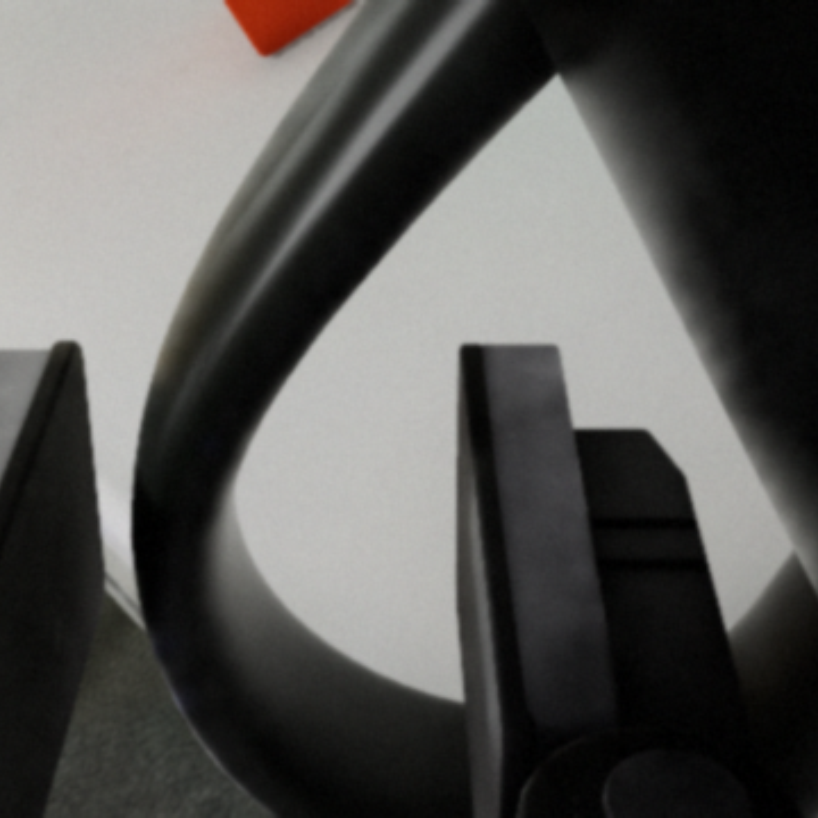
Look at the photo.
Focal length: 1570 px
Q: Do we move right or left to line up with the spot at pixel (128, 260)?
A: left
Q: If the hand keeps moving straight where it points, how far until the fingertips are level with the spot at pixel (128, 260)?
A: 15.0 centimetres
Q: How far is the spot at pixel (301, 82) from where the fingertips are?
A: 18.8 centimetres
